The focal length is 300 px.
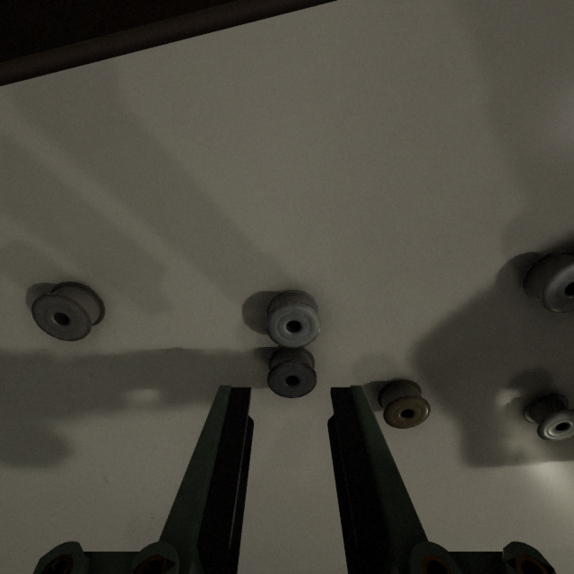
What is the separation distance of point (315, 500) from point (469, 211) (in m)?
0.194

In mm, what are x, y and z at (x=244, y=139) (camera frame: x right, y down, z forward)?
(-14, -49, 100)

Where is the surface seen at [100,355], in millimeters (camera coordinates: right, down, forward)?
(-87, 32, 141)

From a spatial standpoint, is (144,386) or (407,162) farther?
(144,386)

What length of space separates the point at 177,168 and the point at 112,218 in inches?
1.26

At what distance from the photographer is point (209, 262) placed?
4.71 inches

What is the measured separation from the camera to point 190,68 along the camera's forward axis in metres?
0.091

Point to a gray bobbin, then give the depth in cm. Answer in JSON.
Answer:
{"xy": [57, 308], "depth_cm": 11.5}

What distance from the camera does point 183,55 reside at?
8.9cm

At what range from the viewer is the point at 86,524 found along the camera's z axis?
8.21 inches

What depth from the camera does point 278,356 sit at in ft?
0.448

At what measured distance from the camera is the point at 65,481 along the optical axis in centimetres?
18.6

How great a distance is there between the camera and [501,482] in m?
0.188

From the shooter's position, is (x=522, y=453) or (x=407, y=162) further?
(x=522, y=453)

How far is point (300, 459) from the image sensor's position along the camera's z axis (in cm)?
17.7

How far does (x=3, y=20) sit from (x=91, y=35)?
212mm

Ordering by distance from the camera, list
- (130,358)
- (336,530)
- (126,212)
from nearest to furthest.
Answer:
(126,212) < (130,358) < (336,530)

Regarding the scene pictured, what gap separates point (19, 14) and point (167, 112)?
109.6 cm
